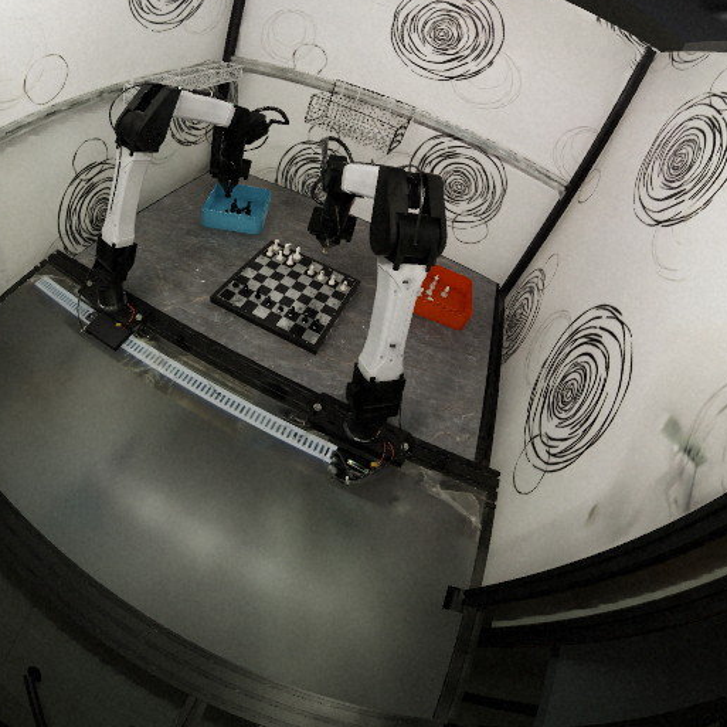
Prompt: So how far is the spot at (578, 299) from the spot at (690, 605)?
1: 62.7 cm
2: 29.0 cm
Response: 1: 62.7 cm

Prompt: Please compare the spot at (690, 605) and the spot at (509, 505) and say which is nearer to the camera.
1: the spot at (690, 605)
2: the spot at (509, 505)
Response: 1: the spot at (690, 605)

Prompt: For my depth test, please say which of the spot at (125, 611) and the spot at (159, 434) is the farther object.
1: the spot at (125, 611)
2: the spot at (159, 434)
Response: 2: the spot at (159, 434)

Prompt: Distance of the spot at (17, 337) from the lens?
1: 57.9 cm
2: 97.0 cm
Response: 1: 57.9 cm

Prompt: What is the Euclidean distance between the spot at (159, 434) and the spot at (554, 373)?
1: 52.3 cm
2: 76.5 cm
3: 111.8 cm
Response: 2: 76.5 cm

